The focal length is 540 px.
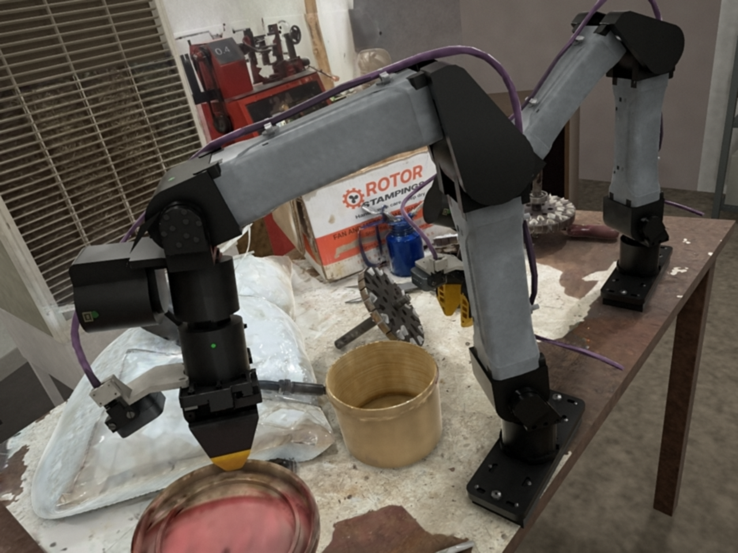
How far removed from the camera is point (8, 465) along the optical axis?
818 mm

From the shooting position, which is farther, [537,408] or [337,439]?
[337,439]

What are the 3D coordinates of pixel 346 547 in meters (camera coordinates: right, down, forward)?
(-0.025, 0.304, 0.605)

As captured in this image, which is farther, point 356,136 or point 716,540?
point 716,540

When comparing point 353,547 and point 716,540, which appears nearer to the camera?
point 353,547

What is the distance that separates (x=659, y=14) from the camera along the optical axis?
0.774 meters

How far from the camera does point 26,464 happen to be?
81.4 centimetres

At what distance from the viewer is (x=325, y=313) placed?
1.050 m

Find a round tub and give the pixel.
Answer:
[389,409]

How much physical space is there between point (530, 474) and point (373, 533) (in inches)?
7.51

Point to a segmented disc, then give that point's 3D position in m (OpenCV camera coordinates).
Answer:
(373, 295), at (0.008, 0.029, 0.834)

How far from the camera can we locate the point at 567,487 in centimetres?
158.5

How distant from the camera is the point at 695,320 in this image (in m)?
1.157

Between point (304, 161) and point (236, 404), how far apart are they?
213mm

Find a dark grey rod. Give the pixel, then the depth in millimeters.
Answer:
(293,389), 764 millimeters

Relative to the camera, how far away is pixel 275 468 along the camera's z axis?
0.511m

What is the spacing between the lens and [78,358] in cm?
45.7

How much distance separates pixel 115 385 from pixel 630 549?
4.709 ft

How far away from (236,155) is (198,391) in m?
0.201

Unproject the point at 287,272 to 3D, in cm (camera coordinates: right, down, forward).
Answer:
(-16.7, -0.9, 110.8)
